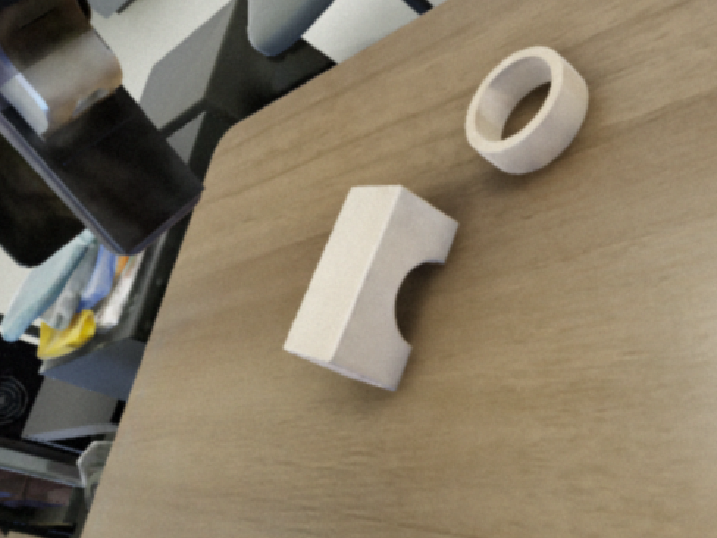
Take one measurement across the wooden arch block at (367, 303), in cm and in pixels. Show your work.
True size ≈ 6.2 cm
Edge pixels: (338, 372), (413, 194)
Size in the image = √((413 - 338)² + (372 - 194)²) = 193 px
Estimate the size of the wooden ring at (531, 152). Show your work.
True size ≈ 4.0 cm
Edge pixels: (482, 155), (571, 67)
Size in the image = √((571 - 482)² + (155 - 67)²) = 125 px
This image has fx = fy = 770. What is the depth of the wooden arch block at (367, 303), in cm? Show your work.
Depth = focal length · true size / size in the image = 770 · 6.2 / 193 = 24.7 cm
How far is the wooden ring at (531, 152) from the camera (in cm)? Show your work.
Depth = focal length · true size / size in the image = 770 · 4.0 / 125 = 24.6 cm
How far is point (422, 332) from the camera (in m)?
0.257
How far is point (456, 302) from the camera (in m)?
0.252
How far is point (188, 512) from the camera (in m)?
0.306
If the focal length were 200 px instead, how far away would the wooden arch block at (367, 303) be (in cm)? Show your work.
Depth = focal length · true size / size in the image = 200 · 6.2 / 193 = 6.4 cm
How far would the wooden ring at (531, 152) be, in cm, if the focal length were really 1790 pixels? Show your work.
Depth = focal length · true size / size in the image = 1790 · 4.0 / 125 = 57.3 cm
